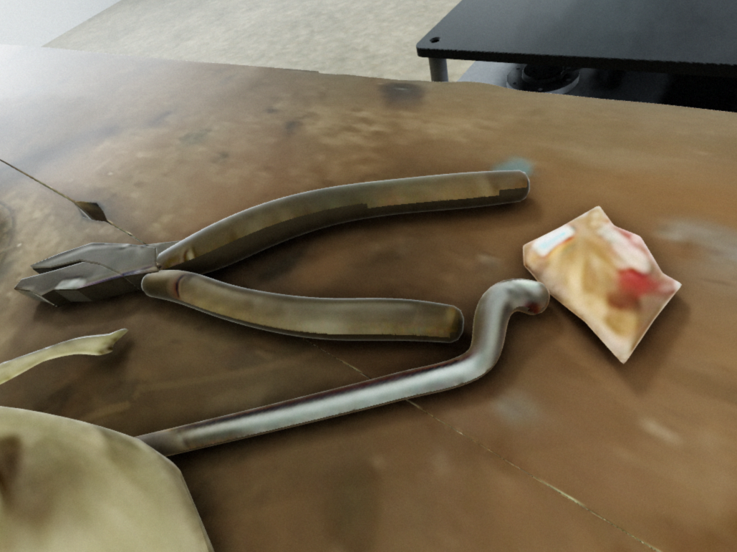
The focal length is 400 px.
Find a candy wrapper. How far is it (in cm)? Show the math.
Position in the image: (586, 253)
Endpoints: (556, 229), (653, 321)
Span in pixels = sqrt((653 - 556)^2 + (321 - 229)^2) = 134 px
Physical span ≈ 3.9 cm
Distance from the camera = focal length * physical span / span in pixels = 400 * 3.9 / 134 = 11.6 cm
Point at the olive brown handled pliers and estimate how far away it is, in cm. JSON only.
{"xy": [309, 214], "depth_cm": 15.7}
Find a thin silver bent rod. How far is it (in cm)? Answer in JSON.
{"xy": [495, 306], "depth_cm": 11.2}
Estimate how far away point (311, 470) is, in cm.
11.0
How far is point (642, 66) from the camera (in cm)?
33.6
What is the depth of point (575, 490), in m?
0.093
